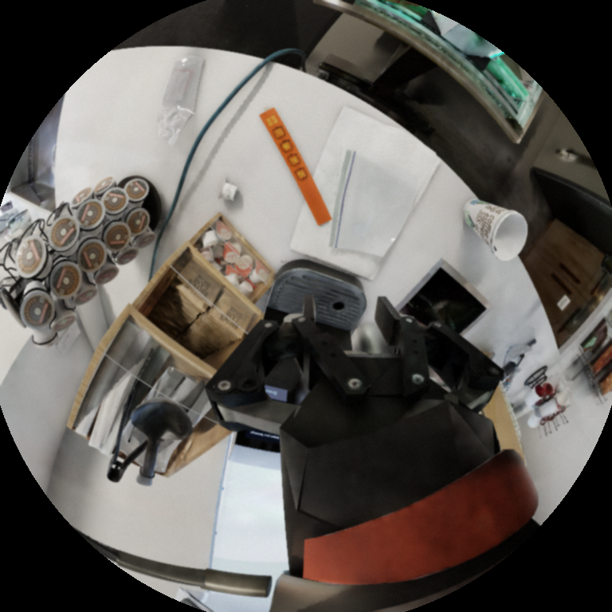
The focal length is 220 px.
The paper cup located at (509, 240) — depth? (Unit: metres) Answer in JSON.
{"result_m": 0.268}

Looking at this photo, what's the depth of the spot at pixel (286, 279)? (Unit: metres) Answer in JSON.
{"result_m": 0.416}

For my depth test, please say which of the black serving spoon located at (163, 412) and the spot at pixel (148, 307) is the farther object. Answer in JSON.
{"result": "spot at pixel (148, 307)"}

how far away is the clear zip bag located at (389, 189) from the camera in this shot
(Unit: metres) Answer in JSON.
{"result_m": 0.316}

